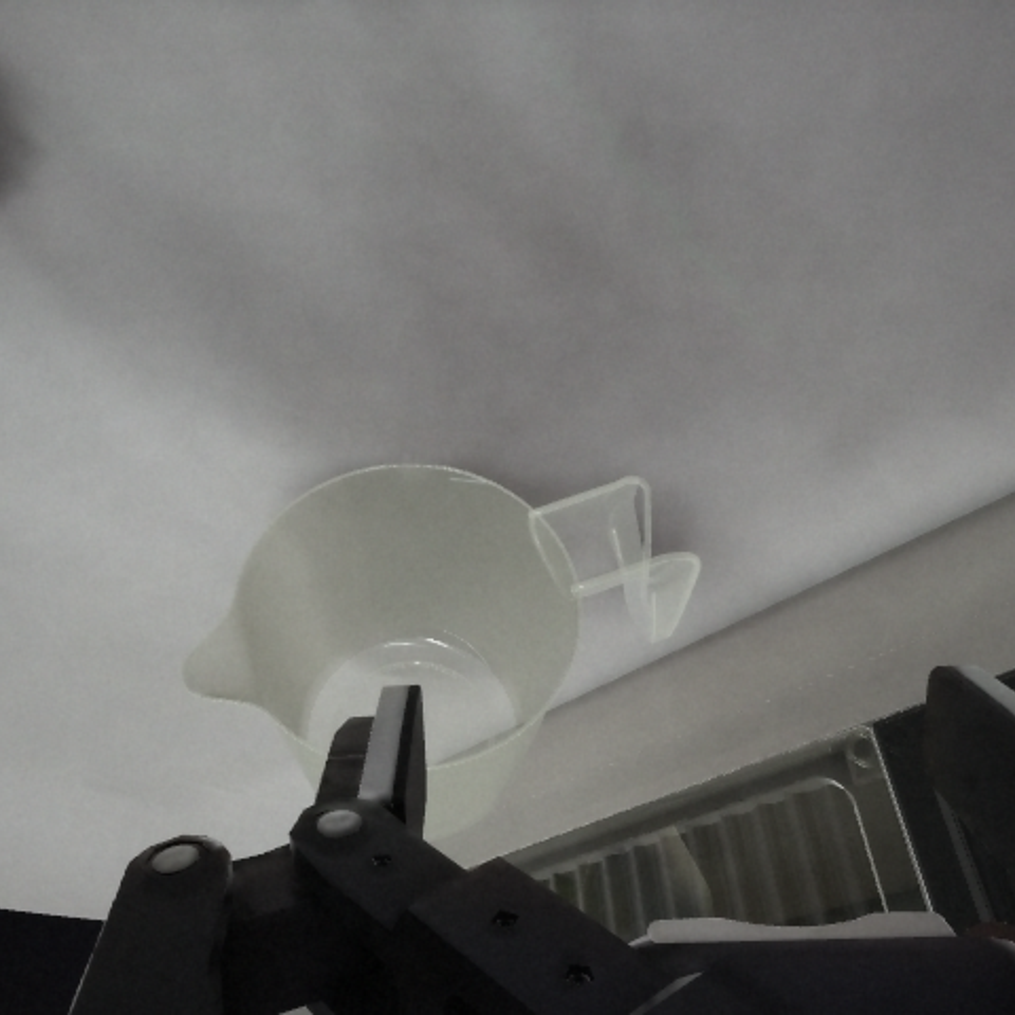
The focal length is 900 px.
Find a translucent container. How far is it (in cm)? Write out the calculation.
Location: (483, 610)
Edges: (317, 484), (543, 715)
Apparent size = sqrt((543 - 317)**2 + (715 - 484)**2) = 323 px
Real size ~ 9.2 cm
Depth = focal length * real size / apparent size = 900 * 9.2 / 323 = 25.6 cm
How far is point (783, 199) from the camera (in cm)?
17.5
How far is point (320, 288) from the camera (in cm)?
19.0
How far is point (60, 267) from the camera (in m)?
0.18
